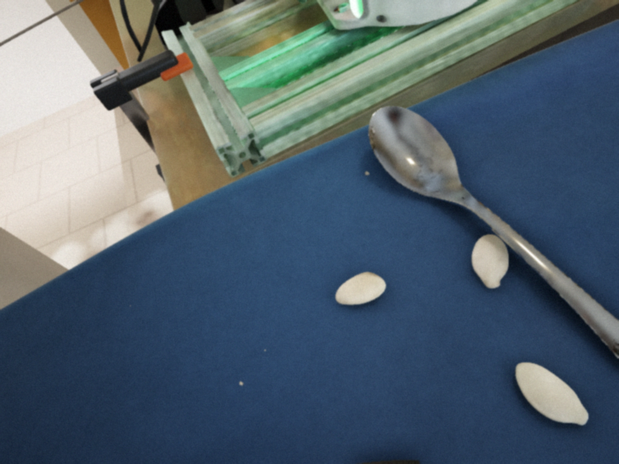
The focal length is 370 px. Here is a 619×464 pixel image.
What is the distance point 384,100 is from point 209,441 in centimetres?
32.2

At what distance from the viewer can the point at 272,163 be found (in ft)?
1.127

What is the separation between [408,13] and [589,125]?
0.225 meters

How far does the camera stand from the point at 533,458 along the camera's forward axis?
0.102m

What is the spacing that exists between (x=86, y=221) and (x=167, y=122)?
140.1 centimetres

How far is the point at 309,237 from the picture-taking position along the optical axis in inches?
6.59

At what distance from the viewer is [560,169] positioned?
0.519 ft

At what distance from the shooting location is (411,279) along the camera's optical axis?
142mm

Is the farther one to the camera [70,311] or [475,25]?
[475,25]

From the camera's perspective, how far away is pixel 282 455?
11.6cm

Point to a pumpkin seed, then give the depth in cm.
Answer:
[484,266], 13.5 cm

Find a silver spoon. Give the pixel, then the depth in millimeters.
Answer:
[425, 169], 175 millimeters

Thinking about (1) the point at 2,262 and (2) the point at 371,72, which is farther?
(1) the point at 2,262

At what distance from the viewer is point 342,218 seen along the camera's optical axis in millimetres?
170

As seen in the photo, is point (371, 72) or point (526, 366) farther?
point (371, 72)

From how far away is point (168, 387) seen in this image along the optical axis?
0.139 metres

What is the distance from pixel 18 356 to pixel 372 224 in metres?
0.169

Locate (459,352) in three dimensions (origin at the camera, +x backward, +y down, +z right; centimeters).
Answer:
(-12.3, 4.0, 5.0)

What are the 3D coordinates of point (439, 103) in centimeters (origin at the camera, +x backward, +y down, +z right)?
(-20.5, -7.2, 7.3)
